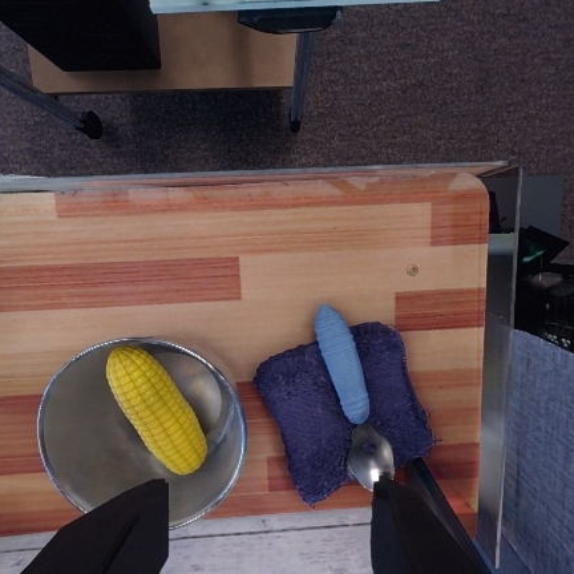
Is the closest approach of the TCP's axis to the purple towel at pixel (307, 403) within 2.7 cm? Return a boolean. Answer: false
Is the closest approach of the TCP's axis to the surface at (336, 383) within 2 cm? Return a boolean. Answer: false
Is the closest approach of the TCP's axis to the yellow corn cob at pixel (162, 419) within 4 cm? Return a boolean. Answer: false
Is the closest approach of the TCP's axis to the spoon at pixel (332, 324) within 2.3 cm? Return a boolean. Answer: false
Is the closest approach of the TCP's axis to the surface at (347, 360) within 1.9 cm? Return a boolean. Answer: false
